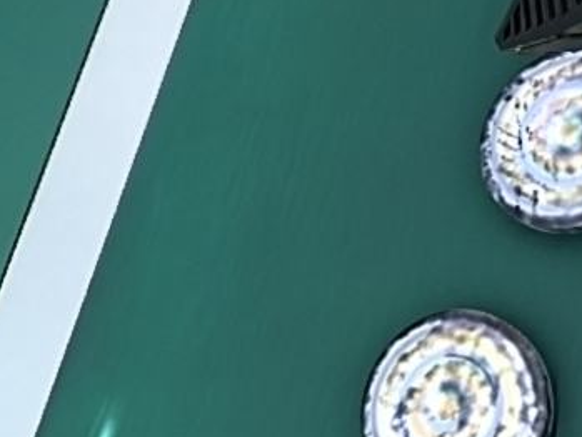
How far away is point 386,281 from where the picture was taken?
0.324 meters

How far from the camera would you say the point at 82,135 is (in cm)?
40.7

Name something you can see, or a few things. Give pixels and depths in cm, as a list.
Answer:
- silver disc (564,105): 30.2 cm

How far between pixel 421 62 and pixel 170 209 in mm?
88

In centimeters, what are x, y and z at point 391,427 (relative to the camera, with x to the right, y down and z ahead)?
(2.3, 4.9, 29.9)

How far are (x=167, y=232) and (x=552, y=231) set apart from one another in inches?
4.84

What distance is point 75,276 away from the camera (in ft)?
1.267

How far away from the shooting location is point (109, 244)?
0.385 m

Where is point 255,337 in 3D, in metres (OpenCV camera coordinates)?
(-0.010, 0.032, 0.341)

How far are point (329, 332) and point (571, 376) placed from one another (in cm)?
6.7

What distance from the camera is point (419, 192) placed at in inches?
12.88

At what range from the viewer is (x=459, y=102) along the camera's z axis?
0.330 metres

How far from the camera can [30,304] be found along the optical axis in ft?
1.290

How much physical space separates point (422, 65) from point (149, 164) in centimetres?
9.5

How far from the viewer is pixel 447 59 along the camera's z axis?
337 mm
